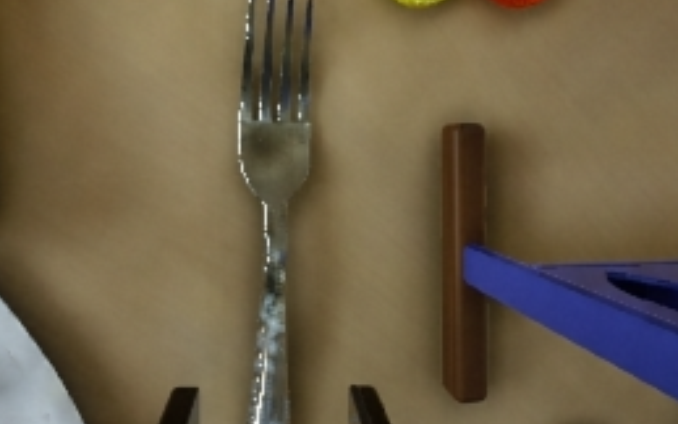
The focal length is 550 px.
What is the distance between the fork at (276, 147) and the point at (30, 14), measured point to point, in cm? A rough figure will do.
10
Tell me how far into the scene the point at (108, 263) sits, measured from the camera. Use cm. A rough figure will do.
19
how far away is the fork at (276, 147) from the camera in this shot
Use cm. A rough figure will do.
20
How far does the point at (328, 181) lie from the point of view of this shot, in cm? A rough figure will do.
21
Which is closer to where the photo was taken from, the point at (498, 69) or the point at (30, 14)?
point at (30, 14)
For this image, determine the depth of the point at (475, 160). Use cm. A rough figure will do.
20
